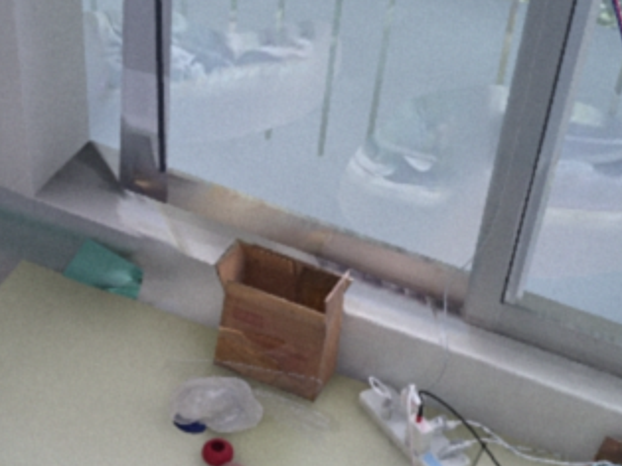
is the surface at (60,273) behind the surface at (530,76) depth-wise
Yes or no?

Yes

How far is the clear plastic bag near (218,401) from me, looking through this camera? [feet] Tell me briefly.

About 7.9 feet.

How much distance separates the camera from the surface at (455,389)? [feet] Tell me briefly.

About 8.0 feet.

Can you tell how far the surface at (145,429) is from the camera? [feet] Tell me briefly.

Estimated at 7.9 feet.

